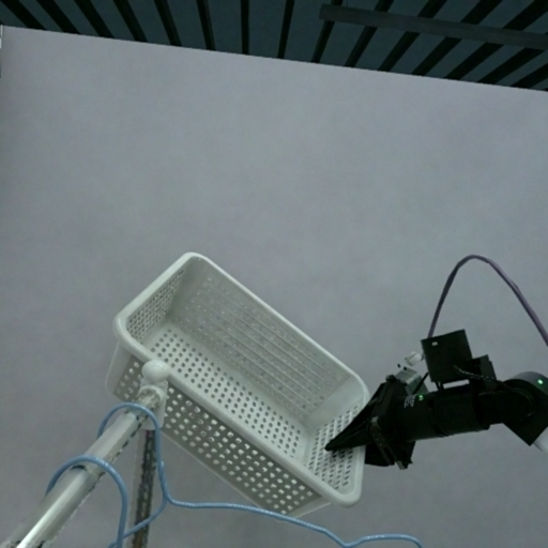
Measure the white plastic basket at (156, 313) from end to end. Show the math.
True size ≈ 34.6 cm
Edges: (129, 303), (361, 483)
Size in the image = √((361 - 129)² + (483 - 303)²) = 294 px
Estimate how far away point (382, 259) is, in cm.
93.0
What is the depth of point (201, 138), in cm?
90.7
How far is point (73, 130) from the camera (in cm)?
89.8
